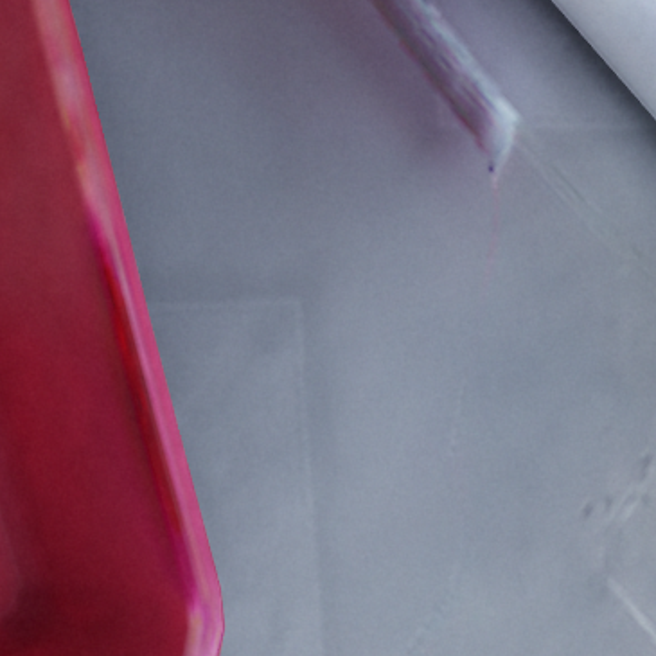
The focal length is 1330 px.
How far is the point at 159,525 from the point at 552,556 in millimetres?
134

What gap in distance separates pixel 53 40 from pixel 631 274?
0.18 m

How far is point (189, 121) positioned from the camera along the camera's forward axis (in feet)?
0.97

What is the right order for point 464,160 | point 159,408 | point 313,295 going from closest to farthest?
point 159,408 < point 313,295 < point 464,160

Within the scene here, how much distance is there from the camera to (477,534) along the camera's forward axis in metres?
0.32

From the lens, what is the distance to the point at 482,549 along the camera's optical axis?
0.32 meters

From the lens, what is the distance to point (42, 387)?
24.5 cm

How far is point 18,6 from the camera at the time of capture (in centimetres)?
22.2

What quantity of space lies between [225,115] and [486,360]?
0.279 feet

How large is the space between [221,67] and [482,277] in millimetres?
80

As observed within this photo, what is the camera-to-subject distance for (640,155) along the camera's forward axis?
0.35 meters

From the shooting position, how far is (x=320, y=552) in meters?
0.30

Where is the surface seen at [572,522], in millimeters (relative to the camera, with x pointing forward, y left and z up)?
(327, -60, -48)

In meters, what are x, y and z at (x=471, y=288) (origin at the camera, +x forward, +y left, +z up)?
(0.322, -0.034, 0.009)

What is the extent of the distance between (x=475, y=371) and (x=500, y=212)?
0.130 feet

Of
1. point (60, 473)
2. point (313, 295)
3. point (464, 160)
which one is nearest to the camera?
point (60, 473)

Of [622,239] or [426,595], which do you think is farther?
[622,239]

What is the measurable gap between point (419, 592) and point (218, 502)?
0.05m

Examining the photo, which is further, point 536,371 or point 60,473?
point 536,371

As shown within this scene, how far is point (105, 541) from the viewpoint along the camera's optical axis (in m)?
0.24

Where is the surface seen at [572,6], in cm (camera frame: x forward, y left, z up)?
(33.0, -5.9, 7.7)

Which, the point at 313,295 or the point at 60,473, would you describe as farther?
the point at 313,295

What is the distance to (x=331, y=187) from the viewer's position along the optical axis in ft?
1.01
